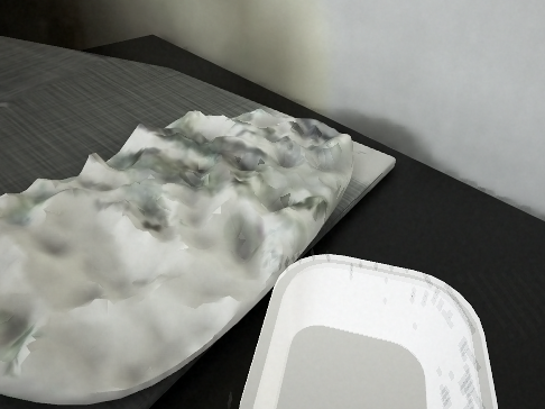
Is pixel 55,11 or is pixel 537,103 the farther one from the camera? Reply in plain English.
Answer:
Looks like pixel 55,11.
What's the camera's distance to pixel 74,76 (centimeters)? Reply in plain English.
Answer:
The depth is 35.1 cm.
What's the camera's distance to pixel 129,281 (centimeters)? Reply in plain English.
Answer:
I'd say 18.4 cm.
which one closer to camera, pixel 125,273 or pixel 49,80? Reply in plain English.
Answer:
Pixel 125,273 is closest.
